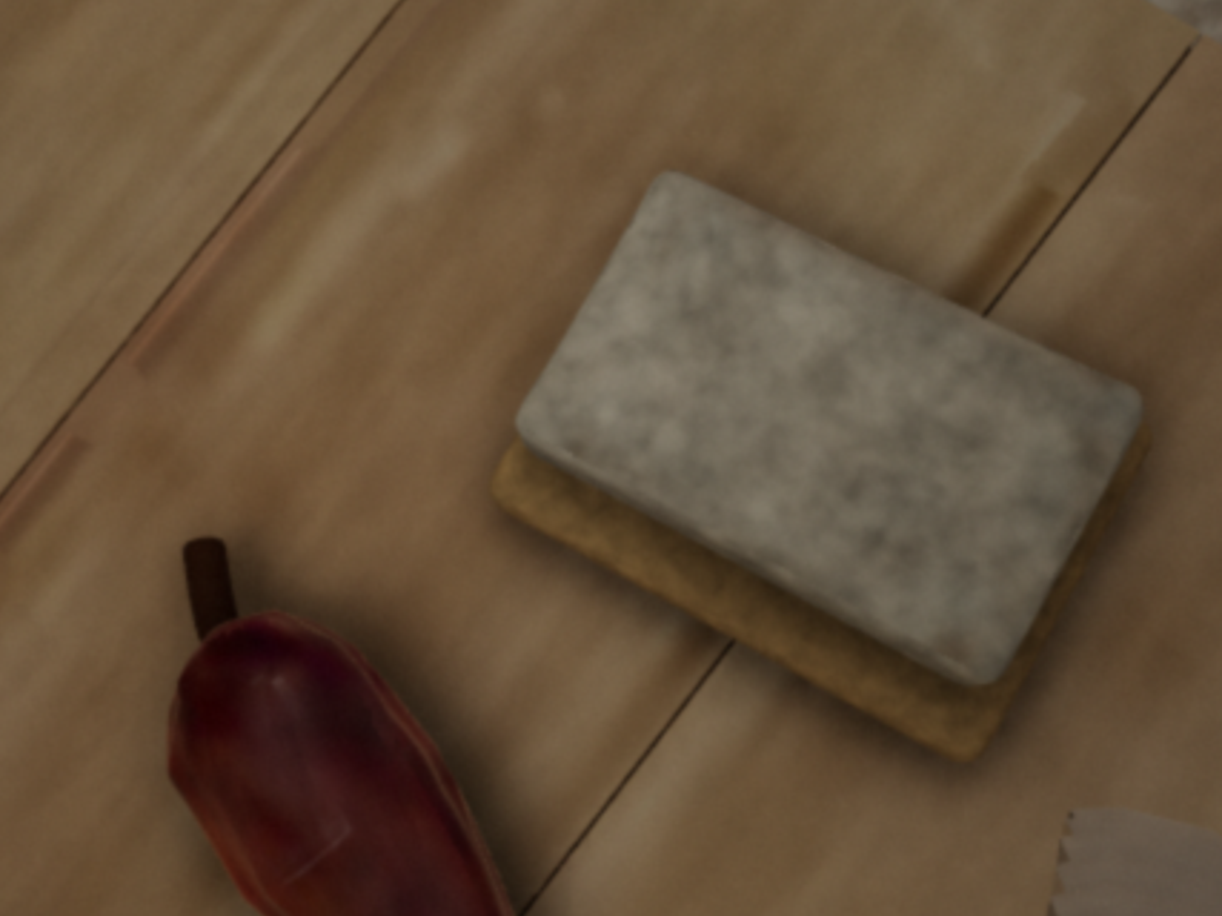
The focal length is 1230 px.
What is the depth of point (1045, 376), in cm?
23.5
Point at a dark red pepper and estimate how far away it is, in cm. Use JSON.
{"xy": [319, 837], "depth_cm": 23.4}
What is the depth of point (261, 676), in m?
0.24
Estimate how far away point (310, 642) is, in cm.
24.8
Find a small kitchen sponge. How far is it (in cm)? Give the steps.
Pixel: (928, 559)
Opposite edges: (575, 319), (1072, 591)
Size in the image = √((1072 - 575)² + (591 - 319)²) = 567 px
True size ≈ 11.2 cm
Distance = focal length · true size / size in the image = 1230 · 11.2 / 567 = 24.3 cm
